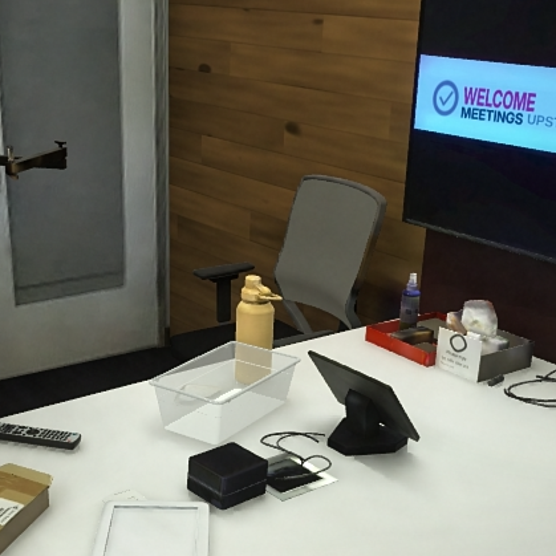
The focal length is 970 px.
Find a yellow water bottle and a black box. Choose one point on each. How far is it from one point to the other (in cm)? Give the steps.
Yellow water bottle: at (248, 329), depth ≈ 235.5 cm
Black box: at (244, 474), depth ≈ 184.5 cm
Gap in the image plane ≈ 32.0 cm
Depth gap = 235.5 - 184.5 = 51.0 cm
Total distance = √(gap in the image plane² + depth gap²) = √(32.0² + 51.0²) = 60.2 cm
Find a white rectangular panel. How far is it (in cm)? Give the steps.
Position in the image: (154, 539)
Edges: (90, 555), (208, 555)
Size in the image = 208 - 90 = 118 px
Real size ≈ 20.3 cm
Depth = focal length · real size / size in the image = 970 · 20.3 / 118 = 166.9 cm
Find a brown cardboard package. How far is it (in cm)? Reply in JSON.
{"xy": [5, 514], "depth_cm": 171.3}
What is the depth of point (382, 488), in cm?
194.4
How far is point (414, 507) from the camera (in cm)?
187.9
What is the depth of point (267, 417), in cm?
224.6
